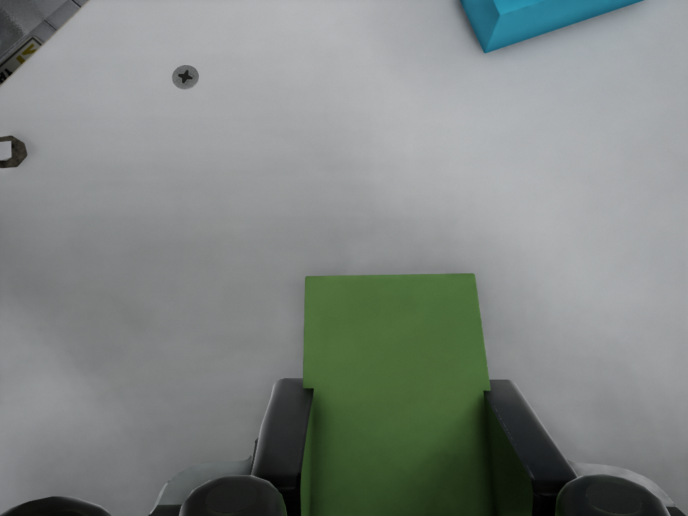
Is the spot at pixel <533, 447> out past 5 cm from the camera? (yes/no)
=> Yes
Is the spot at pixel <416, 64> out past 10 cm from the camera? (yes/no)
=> Yes
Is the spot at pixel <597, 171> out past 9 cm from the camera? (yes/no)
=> Yes
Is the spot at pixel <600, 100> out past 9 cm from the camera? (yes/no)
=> Yes
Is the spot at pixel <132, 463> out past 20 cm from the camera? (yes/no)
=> No
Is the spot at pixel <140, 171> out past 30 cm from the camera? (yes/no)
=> No
